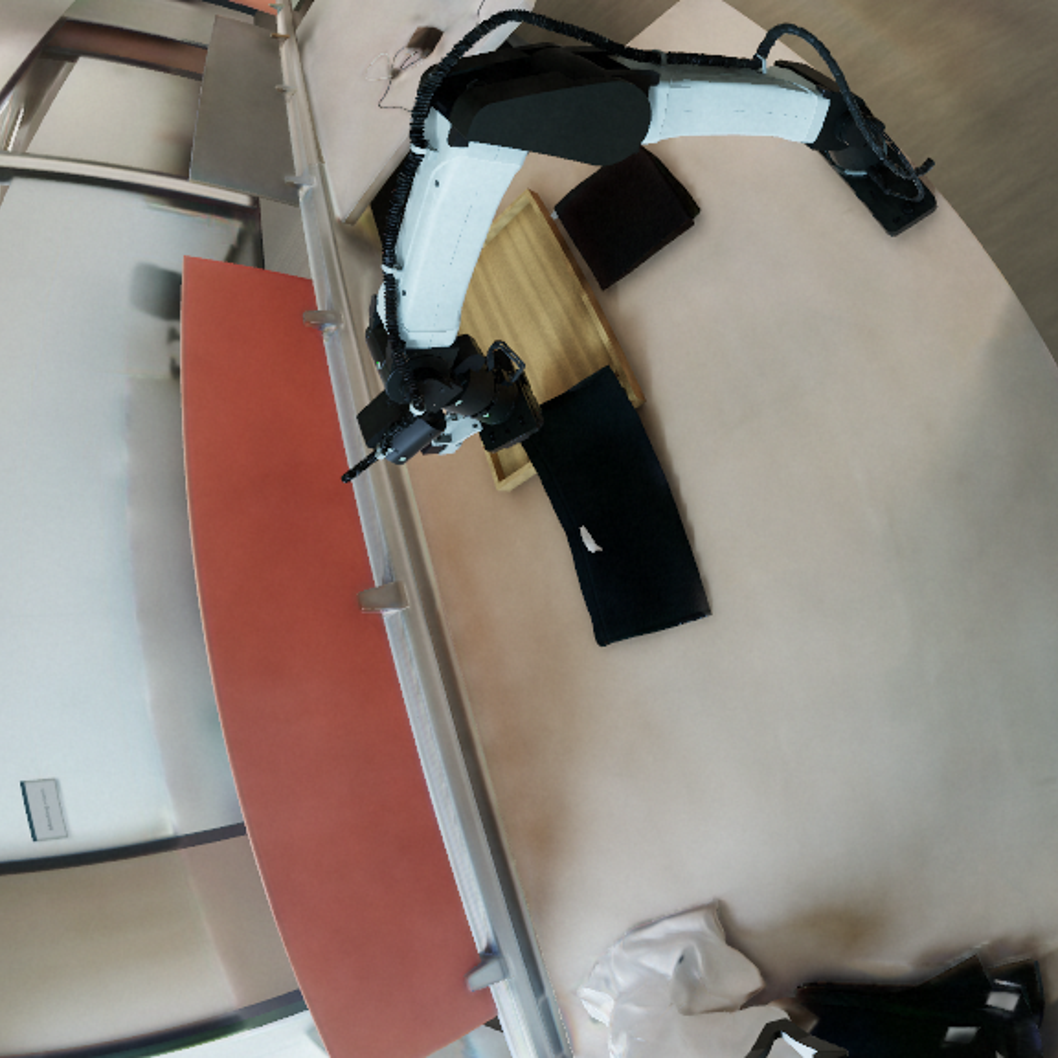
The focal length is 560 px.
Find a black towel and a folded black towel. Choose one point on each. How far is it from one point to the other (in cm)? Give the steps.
Black towel: pixel (619, 551), depth ≈ 64.3 cm
Folded black towel: pixel (634, 208), depth ≈ 59.3 cm
Offset across the image ≈ 43.0 cm
Depth offset = 64.3 − 59.3 = 5.0 cm
Straight-line distance = √(offset across the image² + depth offset²) = √(43.0² + 5.0²) = 43.3 cm
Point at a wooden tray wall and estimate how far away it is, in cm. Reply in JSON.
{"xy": [599, 318], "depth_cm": 64.5}
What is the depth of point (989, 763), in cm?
31.6
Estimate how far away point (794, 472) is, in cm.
49.1
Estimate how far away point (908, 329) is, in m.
0.39
